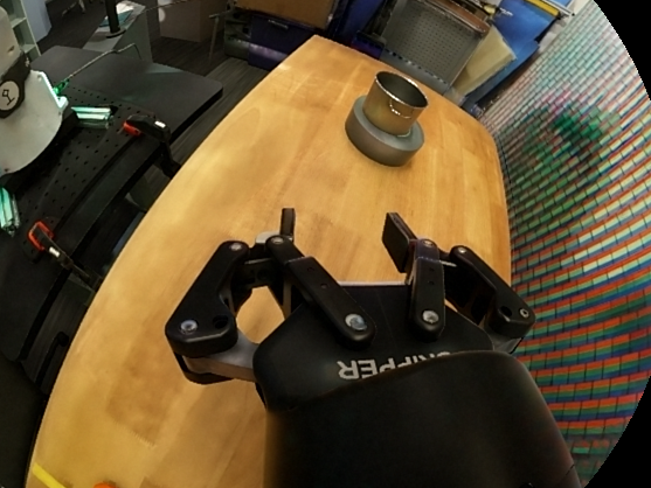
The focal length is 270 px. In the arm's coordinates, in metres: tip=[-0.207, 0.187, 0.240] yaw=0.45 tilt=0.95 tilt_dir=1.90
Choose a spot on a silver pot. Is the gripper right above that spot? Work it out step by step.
Silver pot: pixel (399, 104)
Where the gripper would land: (291, 281)
Offset right in the image: about 0.134 m
Offset up in the image: about 0.235 m
Image right, in the arm's axes = (cos(yaw), sin(yaw)) = (cos(0.45), sin(0.45)) = (0.900, 0.435)
Image up, in the arm's axes = (-sin(yaw), cos(yaw)) = (-0.435, 0.900)
Move = offset right * image right + offset up * image up = 0.134 * (0.900, 0.435) + 0.235 * (-0.435, 0.900) = (0.018, 0.270) m
New position = tip + move = (-0.207, 0.187) + (0.018, 0.270) = (-0.189, 0.457) m
Distance to move = sqrt(0.018^2 + 0.270^2) = 0.271 m
Lined up (within 0.02 m)? 0.271 >= 0.02, so no
